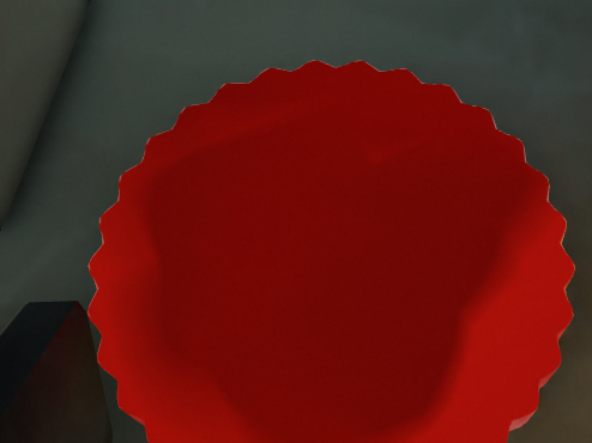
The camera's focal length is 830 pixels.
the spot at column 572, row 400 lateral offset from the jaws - right: 32 mm
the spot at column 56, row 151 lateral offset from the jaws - left: 59 mm
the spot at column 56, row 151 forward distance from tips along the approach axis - 61 mm
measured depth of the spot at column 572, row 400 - 137 mm
